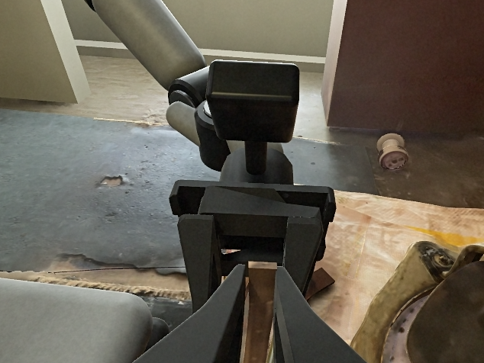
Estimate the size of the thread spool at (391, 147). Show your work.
True span: about 11.5 cm
Opposite edges: (390, 133), (393, 169)
Apparent span = sqrt((393 - 390)^2 + (169 - 133)^2) = 36 px
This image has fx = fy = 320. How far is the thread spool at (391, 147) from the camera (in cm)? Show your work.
Depth = focal length * true span / apparent span = 320 * 11.5 / 36 = 102.2 cm
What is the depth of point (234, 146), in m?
0.243
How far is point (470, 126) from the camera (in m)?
1.190
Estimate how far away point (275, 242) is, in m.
0.225
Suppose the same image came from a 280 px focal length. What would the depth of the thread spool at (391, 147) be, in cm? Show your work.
Depth = focal length * true span / apparent span = 280 * 11.5 / 36 = 89.4 cm
